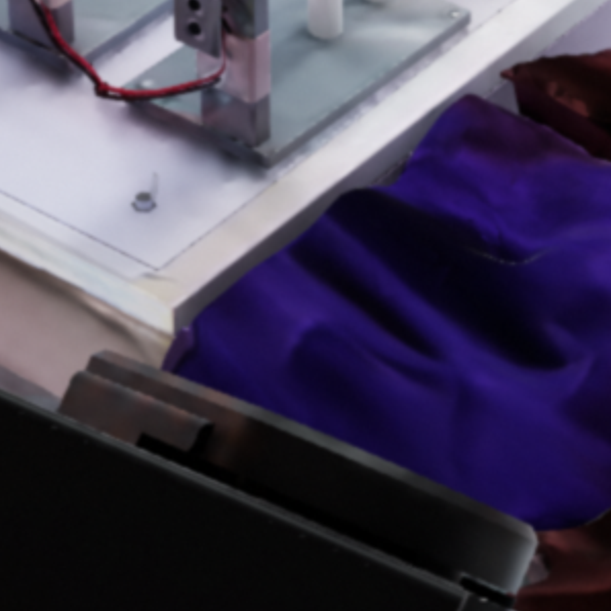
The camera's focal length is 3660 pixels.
Prompt: Tell me how far into the scene the point at column 210, row 427 sits, measured from the camera. In cm, please. Answer in a sentence.
Response: The estimated depth of the point at column 210, row 427 from the camera is 87 cm.

Prompt: How far is the point at column 476, row 275 from where the picture was taken, in cm? Answer in a sentence.
Response: Seen from the camera, the point at column 476, row 275 lies at a depth of 133 cm.

Prompt: How far away does the point at column 386, row 374 sit from the point where this was shot, in cm? Answer in a sentence.
Response: The point at column 386, row 374 is at a depth of 129 cm.

Prompt: The point at column 189, row 279 is how far from the camera, in cm? Answer in a sentence.
Response: The distance from the camera to the point at column 189, row 279 is 129 cm.

Prompt: Does the camera see the point at column 261, row 119 from a shorter distance than the point at column 152, row 507?
Response: no

Prompt: How far do you reckon the point at column 261, row 119 is from the point at column 386, row 374, in cm? Answer in a sentence.
Response: The vector from the point at column 261, row 119 to the point at column 386, row 374 has a length of 11 cm.

Prompt: What's the as-the-crow-flies distance from the point at column 427, row 495 to the point at column 189, row 279, in cm? Answer in a sentence.
Response: In the real scene, the point at column 427, row 495 and the point at column 189, row 279 are separated by 46 cm, point to point.

